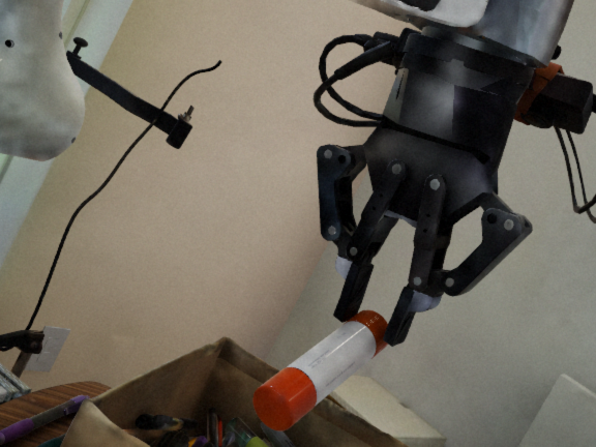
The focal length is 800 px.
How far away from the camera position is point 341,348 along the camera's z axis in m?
0.465

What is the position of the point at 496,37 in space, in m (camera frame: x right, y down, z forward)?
(0.104, -0.097, 0.419)

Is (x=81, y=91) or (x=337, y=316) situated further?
(x=81, y=91)

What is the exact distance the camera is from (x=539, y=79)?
19.25 inches

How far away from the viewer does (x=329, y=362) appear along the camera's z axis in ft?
1.488

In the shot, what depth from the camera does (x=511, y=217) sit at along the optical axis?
17.31 inches

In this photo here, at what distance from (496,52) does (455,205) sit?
0.288 feet

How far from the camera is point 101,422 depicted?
417 millimetres

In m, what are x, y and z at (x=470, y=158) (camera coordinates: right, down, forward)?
(0.098, -0.037, 0.452)

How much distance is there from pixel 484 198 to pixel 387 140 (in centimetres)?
6.8

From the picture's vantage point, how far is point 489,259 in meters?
0.446

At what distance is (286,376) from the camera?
43.6 centimetres

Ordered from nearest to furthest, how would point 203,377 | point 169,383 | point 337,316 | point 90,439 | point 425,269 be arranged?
1. point 90,439
2. point 425,269
3. point 337,316
4. point 169,383
5. point 203,377

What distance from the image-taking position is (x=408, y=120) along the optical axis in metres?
0.444

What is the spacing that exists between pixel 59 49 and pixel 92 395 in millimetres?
353

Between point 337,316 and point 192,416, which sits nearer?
point 337,316

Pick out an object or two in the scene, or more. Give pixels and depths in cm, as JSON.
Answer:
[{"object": "glue stick", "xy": [331, 374], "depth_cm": 45.1}, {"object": "purple-grip pen", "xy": [5, 438], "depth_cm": 54.6}]

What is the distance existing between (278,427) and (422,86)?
0.202 m
